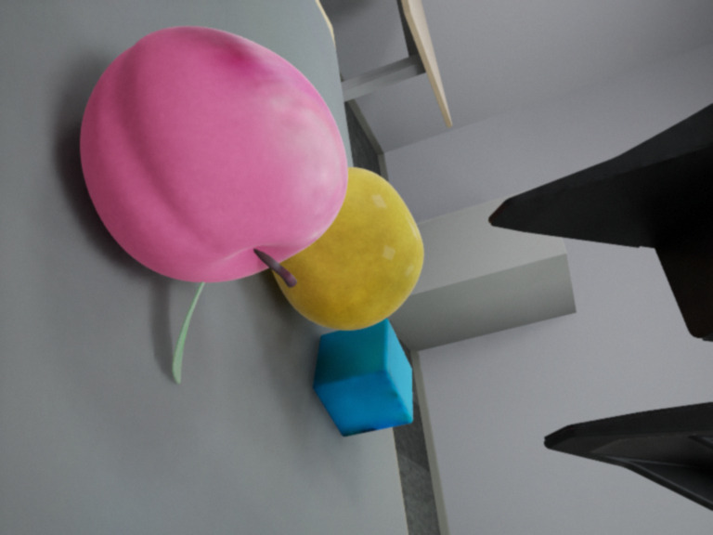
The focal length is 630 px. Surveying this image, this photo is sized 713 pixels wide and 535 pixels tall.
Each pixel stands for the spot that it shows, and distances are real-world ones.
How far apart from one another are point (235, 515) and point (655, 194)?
0.583ft

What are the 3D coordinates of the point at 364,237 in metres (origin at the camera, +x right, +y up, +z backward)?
(0.003, 0.013, -0.264)

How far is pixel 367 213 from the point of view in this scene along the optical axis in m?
0.267

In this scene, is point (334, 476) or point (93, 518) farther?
point (334, 476)

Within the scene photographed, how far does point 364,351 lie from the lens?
1.022ft

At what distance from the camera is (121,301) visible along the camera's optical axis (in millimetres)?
185

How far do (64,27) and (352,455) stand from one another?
9.47 inches

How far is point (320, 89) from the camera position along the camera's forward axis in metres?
0.490

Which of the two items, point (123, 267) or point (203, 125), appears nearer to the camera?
point (203, 125)

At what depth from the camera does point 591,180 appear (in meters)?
0.199

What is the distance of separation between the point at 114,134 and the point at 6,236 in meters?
0.036

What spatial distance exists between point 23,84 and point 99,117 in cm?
2.6

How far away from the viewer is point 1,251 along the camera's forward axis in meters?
0.148

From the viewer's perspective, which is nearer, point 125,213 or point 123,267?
point 125,213

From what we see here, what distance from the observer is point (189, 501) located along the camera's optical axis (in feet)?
0.624

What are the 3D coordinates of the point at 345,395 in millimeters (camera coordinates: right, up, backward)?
(-5, -62, -307)

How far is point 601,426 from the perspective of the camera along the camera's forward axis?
163mm
